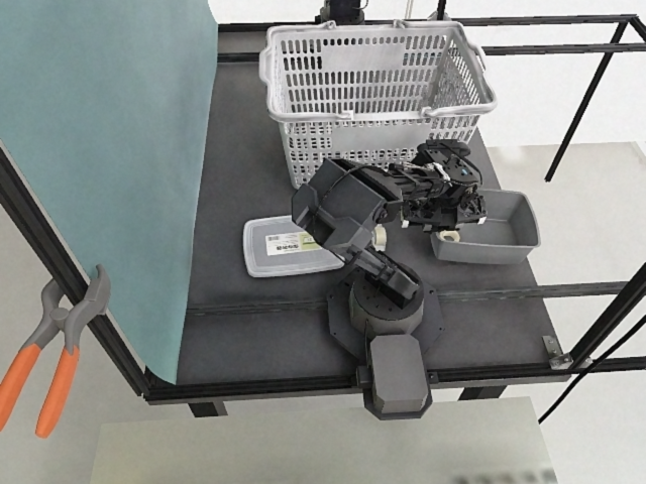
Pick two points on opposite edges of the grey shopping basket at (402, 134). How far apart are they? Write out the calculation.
Actual size ≈ 47.5 cm
Edge pixels: (267, 111), (490, 66)
Size in the image = sqrt((490 - 267)^2 + (111 - 66)^2) = 227 px
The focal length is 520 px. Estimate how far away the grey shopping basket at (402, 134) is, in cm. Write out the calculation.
Distance from the camera = focal length * actual size / size in the image = 520 * 47.5 / 227 = 108.8 cm
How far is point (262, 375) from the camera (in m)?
0.924
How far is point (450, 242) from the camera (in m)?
0.968
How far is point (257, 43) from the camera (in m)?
1.593
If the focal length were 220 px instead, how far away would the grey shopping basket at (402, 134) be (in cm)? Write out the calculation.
Distance from the camera = focal length * actual size / size in the image = 220 * 47.5 / 227 = 46.0 cm
